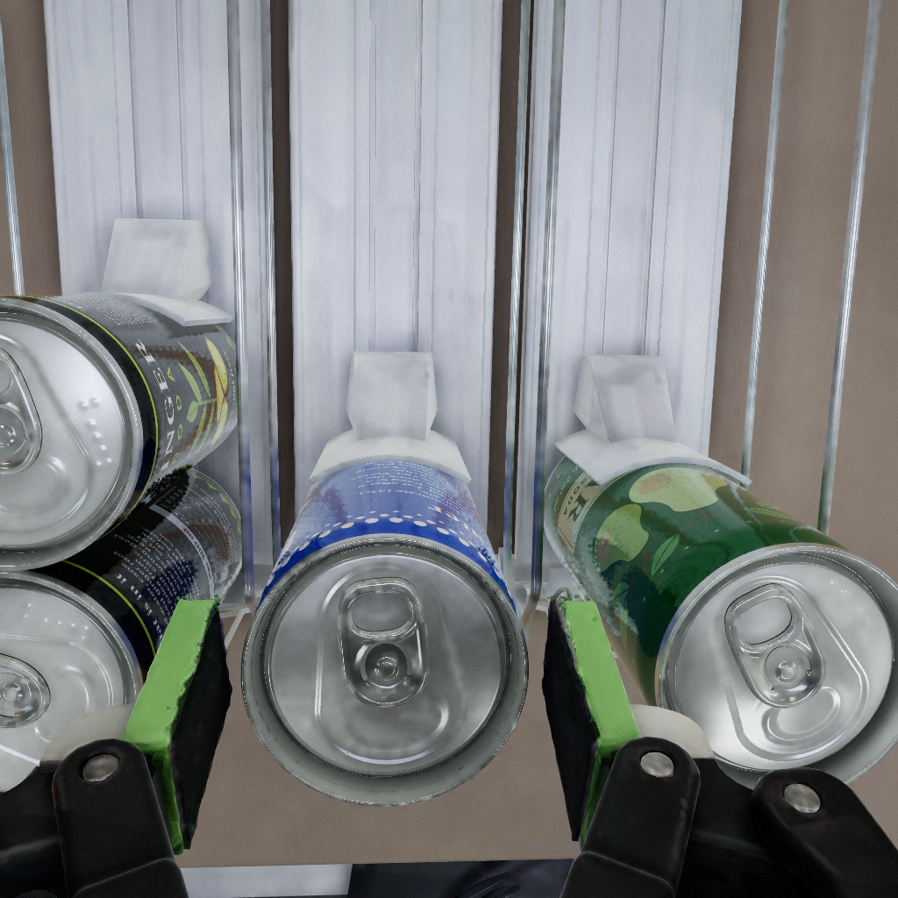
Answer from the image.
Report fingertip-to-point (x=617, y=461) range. around 0.090 m
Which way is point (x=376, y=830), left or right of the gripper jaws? left
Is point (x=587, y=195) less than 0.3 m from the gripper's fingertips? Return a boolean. true
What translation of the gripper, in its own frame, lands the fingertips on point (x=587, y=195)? right 0.062 m, up 0.063 m, forward 0.140 m
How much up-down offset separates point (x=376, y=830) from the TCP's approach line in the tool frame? down 0.158 m
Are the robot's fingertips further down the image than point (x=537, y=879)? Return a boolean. false
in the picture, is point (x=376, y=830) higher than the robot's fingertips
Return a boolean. false
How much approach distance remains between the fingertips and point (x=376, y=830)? around 0.088 m
